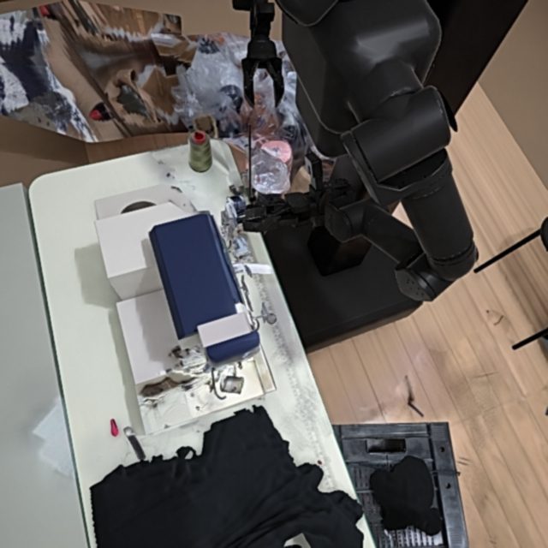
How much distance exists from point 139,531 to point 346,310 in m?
0.959

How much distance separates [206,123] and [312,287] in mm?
737

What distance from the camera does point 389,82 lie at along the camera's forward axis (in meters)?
0.632

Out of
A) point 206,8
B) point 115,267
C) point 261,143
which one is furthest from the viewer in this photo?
point 206,8

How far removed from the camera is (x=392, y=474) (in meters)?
1.151

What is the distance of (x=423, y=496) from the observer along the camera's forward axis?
43.90 inches

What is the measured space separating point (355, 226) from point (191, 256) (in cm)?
37.8

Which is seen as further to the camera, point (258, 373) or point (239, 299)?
point (258, 373)

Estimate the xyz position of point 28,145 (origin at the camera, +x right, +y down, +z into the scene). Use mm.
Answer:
(-1099, -577, 2077)

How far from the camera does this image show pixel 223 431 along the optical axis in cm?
101.7

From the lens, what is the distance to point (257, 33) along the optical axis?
1.189 metres

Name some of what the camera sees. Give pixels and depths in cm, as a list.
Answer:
- olive green thread cone (199, 162): 124.3 cm
- industrial sewing machine (182, 273): 83.6 cm

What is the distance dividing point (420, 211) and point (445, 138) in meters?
0.117

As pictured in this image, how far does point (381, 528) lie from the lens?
1133mm

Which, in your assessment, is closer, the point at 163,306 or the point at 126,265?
the point at 126,265

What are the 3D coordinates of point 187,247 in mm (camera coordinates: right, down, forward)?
(-159, -48, 857)

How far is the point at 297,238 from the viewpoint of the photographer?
1717 millimetres

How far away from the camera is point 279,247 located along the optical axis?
5.569 feet
